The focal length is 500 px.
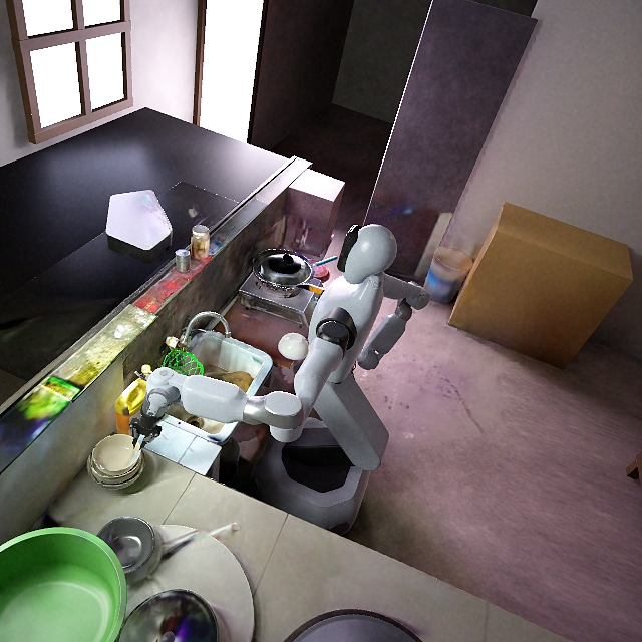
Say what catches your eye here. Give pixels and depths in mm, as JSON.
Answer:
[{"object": "white bowl", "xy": [297, 351], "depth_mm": 2233}, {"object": "wok lid", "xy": [277, 271], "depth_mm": 2359}]

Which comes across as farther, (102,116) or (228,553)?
(102,116)

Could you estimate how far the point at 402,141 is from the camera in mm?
3424

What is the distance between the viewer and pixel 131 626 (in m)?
1.258

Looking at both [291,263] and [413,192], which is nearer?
[291,263]

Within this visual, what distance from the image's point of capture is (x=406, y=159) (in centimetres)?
350.2

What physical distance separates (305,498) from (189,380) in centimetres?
106.1

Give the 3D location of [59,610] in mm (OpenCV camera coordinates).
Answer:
(-628, 695, 1203)

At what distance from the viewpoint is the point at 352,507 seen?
2.228 metres

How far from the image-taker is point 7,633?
114.6 cm

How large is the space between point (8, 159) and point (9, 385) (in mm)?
1372

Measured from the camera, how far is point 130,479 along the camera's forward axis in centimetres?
161.1

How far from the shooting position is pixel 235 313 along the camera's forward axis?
94.47 inches

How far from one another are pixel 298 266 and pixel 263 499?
1.079 meters

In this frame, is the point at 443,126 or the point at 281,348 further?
the point at 443,126

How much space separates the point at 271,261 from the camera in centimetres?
240.4

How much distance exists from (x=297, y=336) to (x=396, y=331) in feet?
1.463

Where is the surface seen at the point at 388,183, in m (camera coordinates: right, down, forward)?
(0.490, -0.998, 3.623)
